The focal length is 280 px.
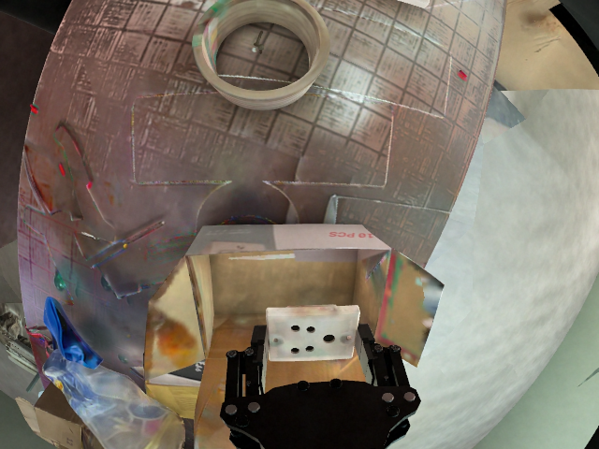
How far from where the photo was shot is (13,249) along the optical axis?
1032 millimetres

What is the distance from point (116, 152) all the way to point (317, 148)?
0.599 feet

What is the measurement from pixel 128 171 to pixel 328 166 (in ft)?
0.591

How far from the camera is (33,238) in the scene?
8.30 inches

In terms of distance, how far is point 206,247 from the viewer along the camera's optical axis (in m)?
0.189

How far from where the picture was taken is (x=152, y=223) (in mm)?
230

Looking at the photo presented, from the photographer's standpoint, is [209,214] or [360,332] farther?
[209,214]

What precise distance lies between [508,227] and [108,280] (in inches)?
77.55

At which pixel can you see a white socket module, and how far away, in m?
(312, 331), 0.165 m

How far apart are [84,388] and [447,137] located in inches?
17.23

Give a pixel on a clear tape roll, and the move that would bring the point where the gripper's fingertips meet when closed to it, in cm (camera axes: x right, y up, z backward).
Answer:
(243,13), offset (-5.2, 23.7, 0.2)

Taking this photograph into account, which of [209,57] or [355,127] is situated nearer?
[209,57]

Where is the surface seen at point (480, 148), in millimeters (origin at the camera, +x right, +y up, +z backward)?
(996, 419, -1261)

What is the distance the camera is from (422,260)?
0.923ft

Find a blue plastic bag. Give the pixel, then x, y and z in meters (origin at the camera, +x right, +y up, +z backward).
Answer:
[58,323], at (-0.237, -0.097, -0.188)

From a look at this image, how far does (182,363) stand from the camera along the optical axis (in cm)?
18.5

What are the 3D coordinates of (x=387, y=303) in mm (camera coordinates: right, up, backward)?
(72, -64, -211)

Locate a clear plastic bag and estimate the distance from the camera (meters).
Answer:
[120, 402], 0.214 meters

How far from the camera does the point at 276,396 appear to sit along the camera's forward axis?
0.361ft

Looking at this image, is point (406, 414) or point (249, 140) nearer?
point (406, 414)

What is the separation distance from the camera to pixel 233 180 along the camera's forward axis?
230 millimetres
